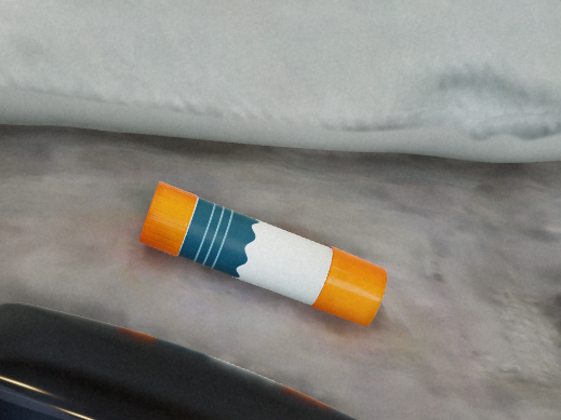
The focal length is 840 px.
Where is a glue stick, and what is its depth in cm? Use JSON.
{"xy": [173, 218], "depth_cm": 34.6}
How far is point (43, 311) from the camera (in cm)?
28.7
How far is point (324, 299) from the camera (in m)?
0.351
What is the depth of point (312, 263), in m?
0.349
